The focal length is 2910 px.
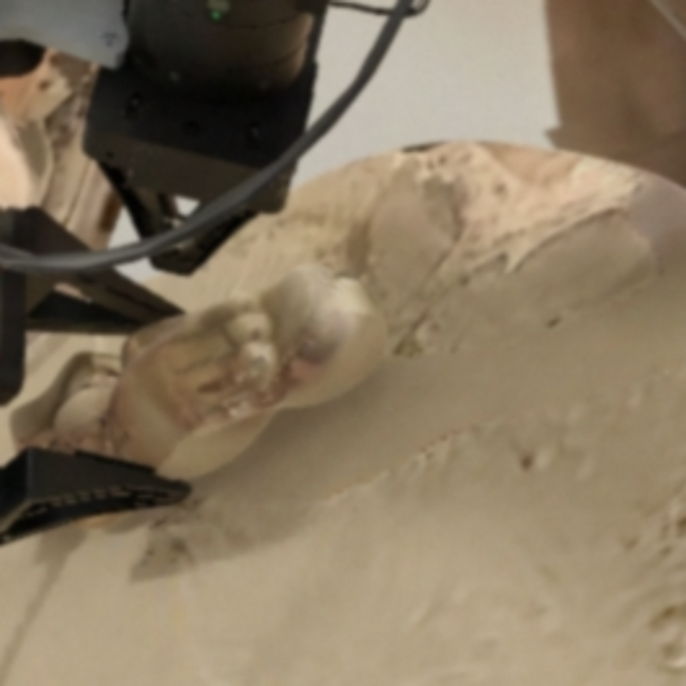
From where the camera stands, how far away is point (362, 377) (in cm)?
102.8

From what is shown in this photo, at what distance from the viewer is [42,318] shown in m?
1.081

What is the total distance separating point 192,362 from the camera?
3.375 ft

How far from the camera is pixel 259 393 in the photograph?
100.7 centimetres

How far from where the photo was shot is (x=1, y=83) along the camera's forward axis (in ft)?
4.728

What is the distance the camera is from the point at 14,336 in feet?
3.333

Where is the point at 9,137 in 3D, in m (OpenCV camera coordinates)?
(-0.161, -0.099, 1.400)

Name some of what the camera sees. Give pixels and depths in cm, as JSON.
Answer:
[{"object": "carving", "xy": [202, 416], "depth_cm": 101.9}]

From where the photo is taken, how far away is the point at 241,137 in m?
0.899

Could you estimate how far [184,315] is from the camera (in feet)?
3.453
